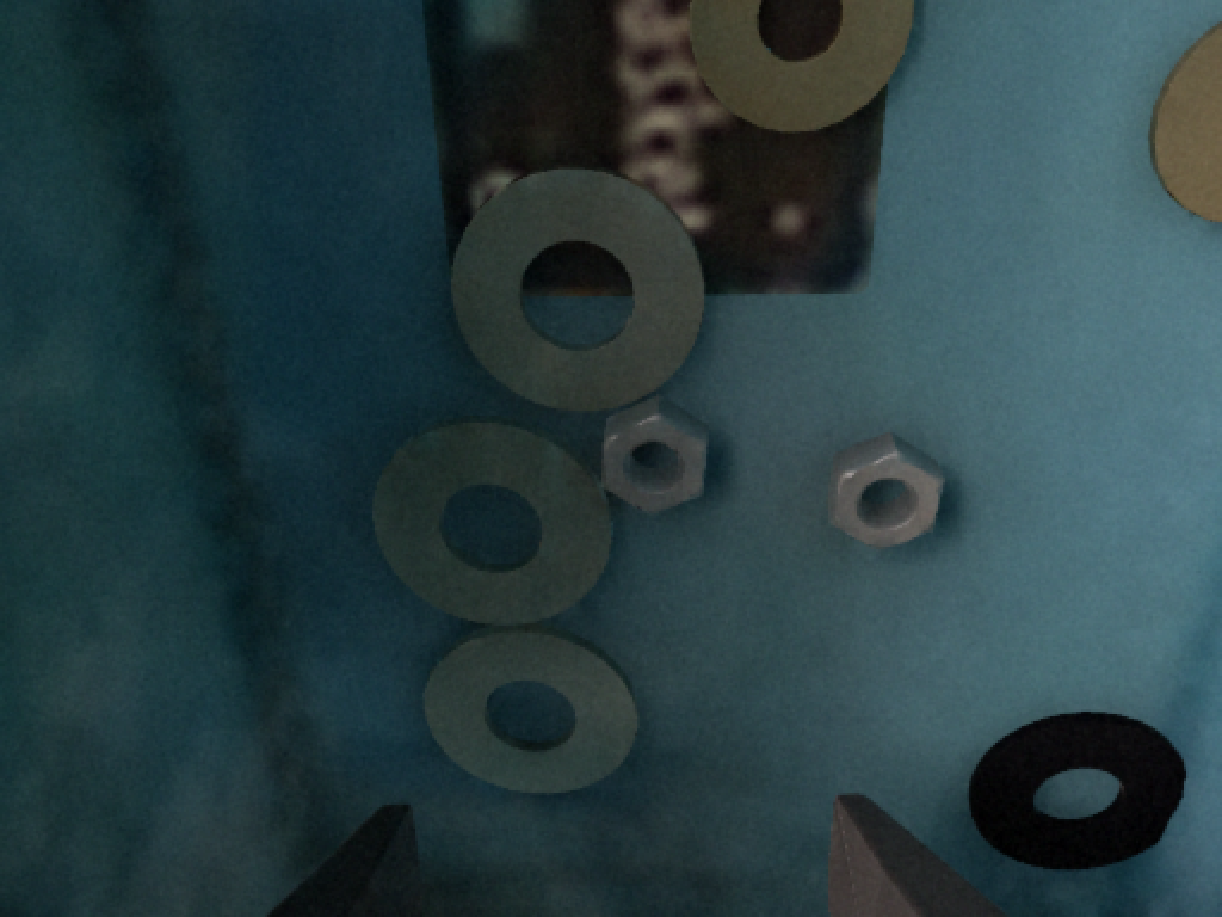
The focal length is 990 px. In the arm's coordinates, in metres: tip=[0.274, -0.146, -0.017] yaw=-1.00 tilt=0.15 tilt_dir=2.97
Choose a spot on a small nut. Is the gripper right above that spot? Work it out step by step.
Small nut: pixel (869, 459)
Where the gripper would land: (635, 730)
Offset right in the picture ≈ 0.023 m
Offset up in the picture ≈ 0.039 m
Picture right, in the arm's axes = (cos(yaw), sin(yaw)) = (cos(-1.00), sin(-1.00)) = (0.540, -0.841)
Picture up, in the arm's axes = (-sin(yaw), cos(yaw)) = (0.841, 0.540)
Move = offset right · picture right + offset up · picture up = 0.023 · (0.540, -0.841) + 0.039 · (0.841, 0.540) = (0.045, 0.002) m
Target = tip + move = (0.274, -0.146) + (0.045, 0.002) = (0.319, -0.144) m
Length of the move = √(0.045² + 0.002²) = 0.045 m
Lined up (within 0.02 m)? 0.045 ≥ 0.02, so no
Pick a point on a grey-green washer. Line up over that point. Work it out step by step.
Grey-green washer: pixel (500, 299)
Where the gripper would land: (635, 730)
Offset right in the picture ≈ -0.012 m
Offset up in the picture ≈ 0.053 m
Picture right, in the arm's axes = (cos(yaw), sin(yaw)) = (cos(-1.00), sin(-1.00)) = (0.540, -0.841)
Picture up, in the arm's axes = (-sin(yaw), cos(yaw)) = (0.841, 0.540)
Move = offset right · picture right + offset up · picture up = -0.012 · (0.540, -0.841) + 0.053 · (0.841, 0.540) = (0.038, 0.039) m
Target = tip + move = (0.274, -0.146) + (0.038, 0.039) = (0.312, -0.107) m
Length of the move = √(0.038² + 0.039²) = 0.054 m
Lined up to begin with (within 0.02 m)? 0.054 ≥ 0.02, so no
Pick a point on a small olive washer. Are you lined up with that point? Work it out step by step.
Small olive washer: pixel (757, 91)
Where the gripper would land: (635, 730)
Offset right in the picture ≈ 0.010 m
Offset up in the picture ≈ 0.072 m
Picture right, in the arm's axes = (cos(yaw), sin(yaw)) = (cos(-1.00), sin(-1.00)) = (0.540, -0.841)
Picture up, in the arm's axes = (-sin(yaw), cos(yaw)) = (0.841, 0.540)
Move = offset right · picture right + offset up · picture up = 0.010 · (0.540, -0.841) + 0.072 · (0.841, 0.540) = (0.066, 0.030) m
Target = tip + move = (0.274, -0.146) + (0.066, 0.030) = (0.340, -0.116) m
Length of the move = √(0.066² + 0.030²) = 0.072 m
Lined up (within 0.02 m)? 0.072 ≥ 0.02, so no
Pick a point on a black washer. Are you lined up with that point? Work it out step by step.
Black washer: pixel (1046, 751)
Where the gripper would land: (635, 730)
Offset right in the picture ≈ 0.047 m
Offset up in the picture ≈ 0.001 m
Picture right, in the arm's axes = (cos(yaw), sin(yaw)) = (cos(-1.00), sin(-1.00)) = (0.540, -0.841)
Picture up, in the arm's axes = (-sin(yaw), cos(yaw)) = (0.841, 0.540)
Move = offset right · picture right + offset up · picture up = 0.047 · (0.540, -0.841) + 0.001 · (0.841, 0.540) = (0.026, -0.039) m
Target = tip + move = (0.274, -0.146) + (0.026, -0.039) = (0.300, -0.185) m
Length of the move = √(0.026² + (-0.039)²) = 0.047 m
Lined up (within 0.02 m)? 0.047 ≥ 0.02, so no
